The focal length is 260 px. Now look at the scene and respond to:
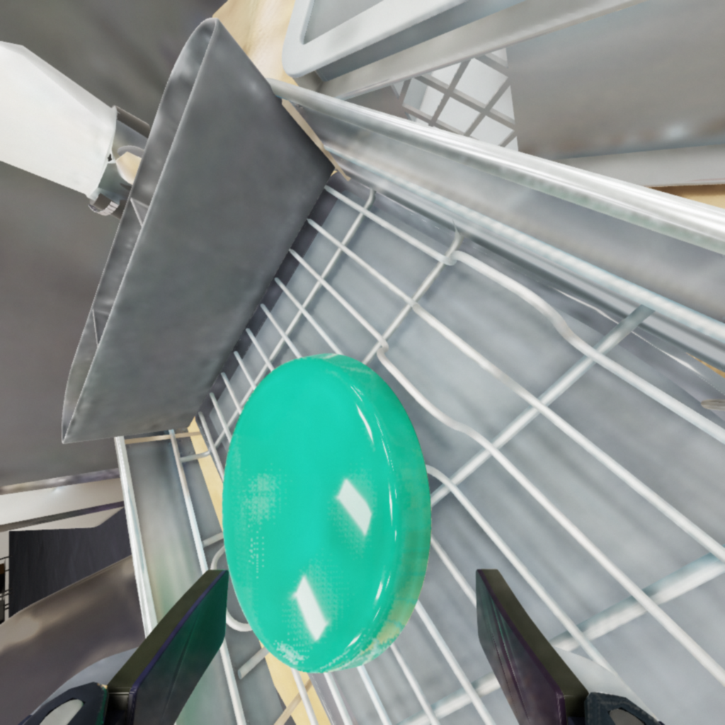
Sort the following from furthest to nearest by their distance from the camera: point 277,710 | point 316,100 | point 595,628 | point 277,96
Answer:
point 277,710 → point 277,96 → point 316,100 → point 595,628

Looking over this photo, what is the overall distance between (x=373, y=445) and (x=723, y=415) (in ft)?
0.484

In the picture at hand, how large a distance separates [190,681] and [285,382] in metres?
0.137

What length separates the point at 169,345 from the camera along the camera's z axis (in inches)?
8.36

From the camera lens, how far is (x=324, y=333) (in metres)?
0.205

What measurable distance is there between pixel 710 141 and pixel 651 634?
9.05 inches

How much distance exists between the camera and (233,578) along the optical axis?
0.179 m

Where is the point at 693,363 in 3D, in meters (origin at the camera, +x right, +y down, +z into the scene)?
(0.136, 0.000, 0.107)

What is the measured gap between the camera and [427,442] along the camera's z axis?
0.568ft

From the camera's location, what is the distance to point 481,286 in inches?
6.42

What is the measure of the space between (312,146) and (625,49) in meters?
0.162

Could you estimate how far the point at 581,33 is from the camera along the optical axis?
102 mm

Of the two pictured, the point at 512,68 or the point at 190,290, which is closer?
the point at 512,68

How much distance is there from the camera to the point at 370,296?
0.205 m

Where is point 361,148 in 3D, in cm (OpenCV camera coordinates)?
(-0.1, -11.9, 14.5)

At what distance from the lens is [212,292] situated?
0.205 metres

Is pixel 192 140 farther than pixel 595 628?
Yes
